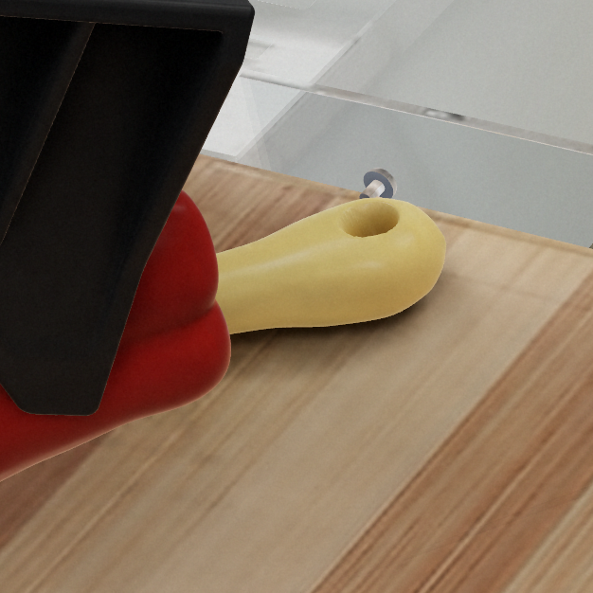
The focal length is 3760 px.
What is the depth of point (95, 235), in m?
0.552
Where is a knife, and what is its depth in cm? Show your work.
Position in the image: (373, 264)
Edge pixels: (316, 213), (343, 323)
Apparent span = sqrt((343 - 316)^2 + (323 - 213)^2) = 113 px
Actual span: about 2.2 cm
Distance = focal length * actual span / apparent span = 3760 * 2.2 / 113 = 73.2 cm
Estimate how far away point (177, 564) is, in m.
0.660
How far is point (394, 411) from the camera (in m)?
0.680
